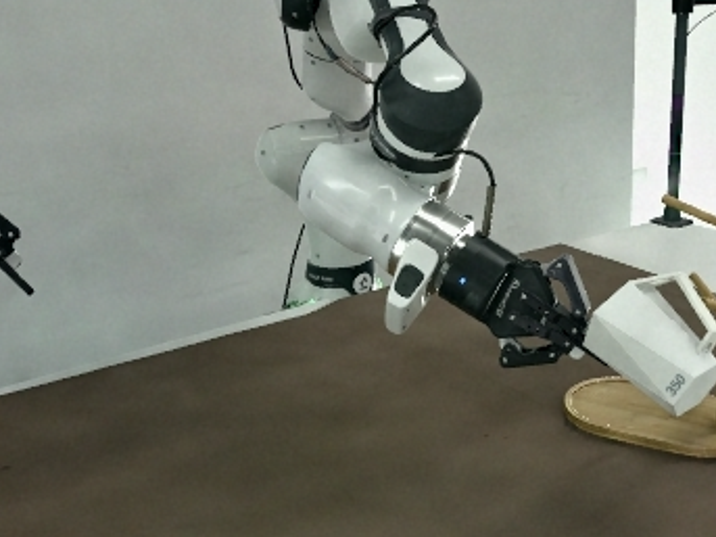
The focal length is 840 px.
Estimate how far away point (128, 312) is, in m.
1.744
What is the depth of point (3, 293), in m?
1.594
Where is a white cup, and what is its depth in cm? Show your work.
Pixel: (643, 331)
Endpoints: (629, 380), (697, 292)
Apparent span = √((697 - 629)² + (380 - 292)²) = 111 px
Physical span ≈ 9.8 cm
Distance = focal length · physical span / apparent span = 840 · 9.8 / 111 = 74.2 cm
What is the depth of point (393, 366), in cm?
111.8
